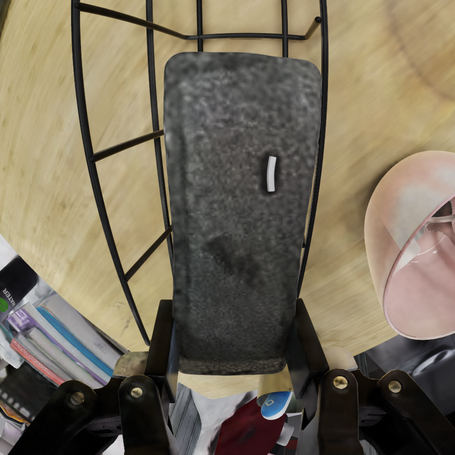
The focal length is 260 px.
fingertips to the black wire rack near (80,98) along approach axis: 0.018 m.
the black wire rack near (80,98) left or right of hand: Left.
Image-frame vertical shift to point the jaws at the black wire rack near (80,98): Up.
